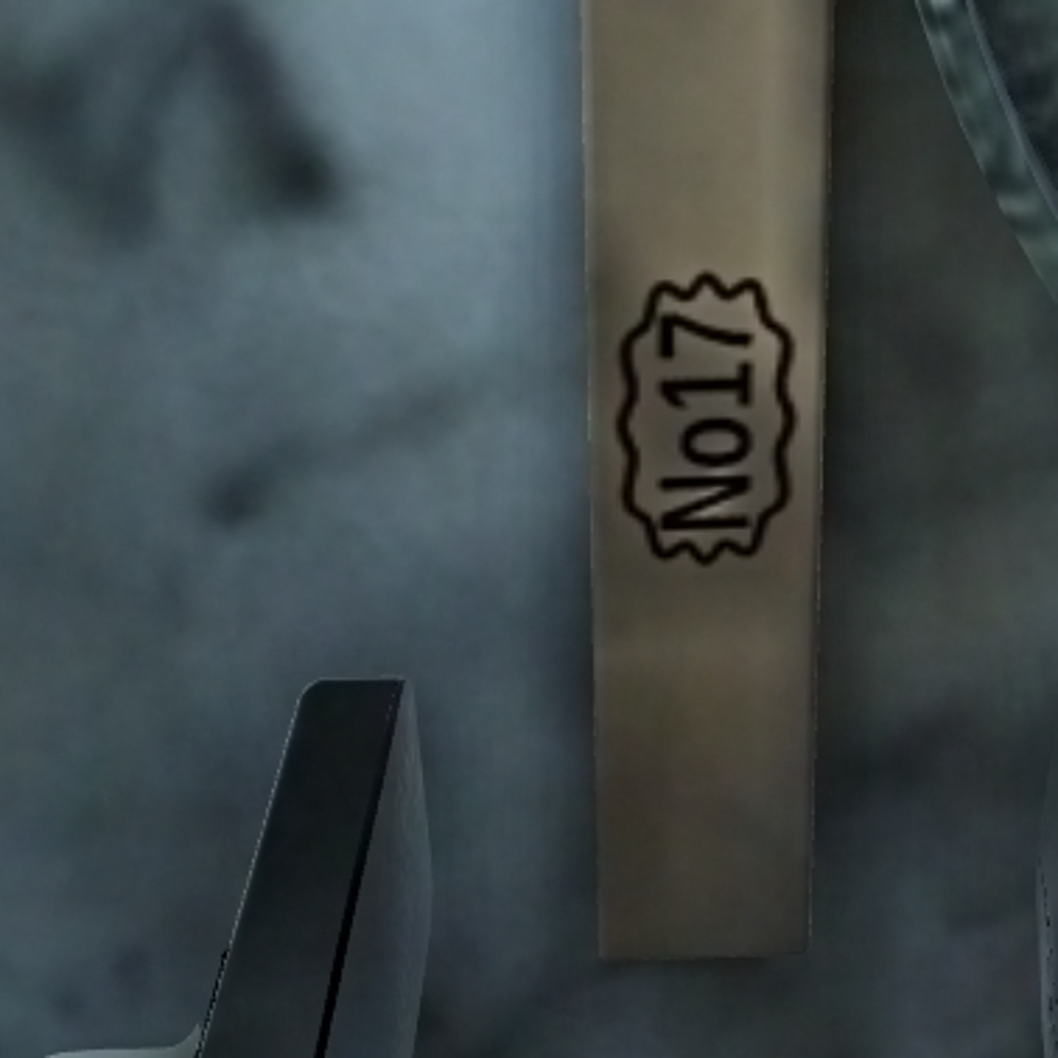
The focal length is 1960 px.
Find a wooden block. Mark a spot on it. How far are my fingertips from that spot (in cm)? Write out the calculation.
Where the fingertips would meet: pixel (728, 769), depth ≈ 13.0 cm
Wooden block: pixel (737, 779), depth ≈ 12.2 cm
Ahead = object depth − fingertip depth = 12.2 − 13.0 = -0.8 cm
Right of the fingertips ≈ 0.0 cm
Down from the fingertips ≈ -0.1 cm
Distance = √(ahead² + right² + down²) = √((-0.8)² + 0.0² + (-0.1)²) = 0.8 cm
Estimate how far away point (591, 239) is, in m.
0.11
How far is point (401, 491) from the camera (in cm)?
14.3
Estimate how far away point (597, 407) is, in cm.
11.3
